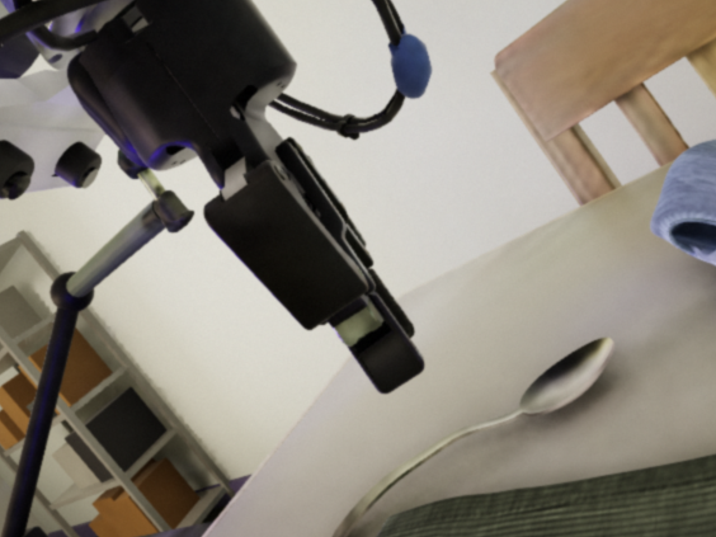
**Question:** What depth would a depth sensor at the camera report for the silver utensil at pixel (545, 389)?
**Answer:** 28.0 centimeters

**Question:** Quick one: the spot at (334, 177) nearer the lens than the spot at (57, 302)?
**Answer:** No

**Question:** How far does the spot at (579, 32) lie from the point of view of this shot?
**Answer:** 54.1 centimeters

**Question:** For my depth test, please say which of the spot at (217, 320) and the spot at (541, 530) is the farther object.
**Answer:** The spot at (217, 320)

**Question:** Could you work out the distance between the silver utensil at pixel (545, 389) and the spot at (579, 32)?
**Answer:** 38.6 centimeters

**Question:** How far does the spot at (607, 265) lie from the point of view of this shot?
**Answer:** 36.6 centimeters

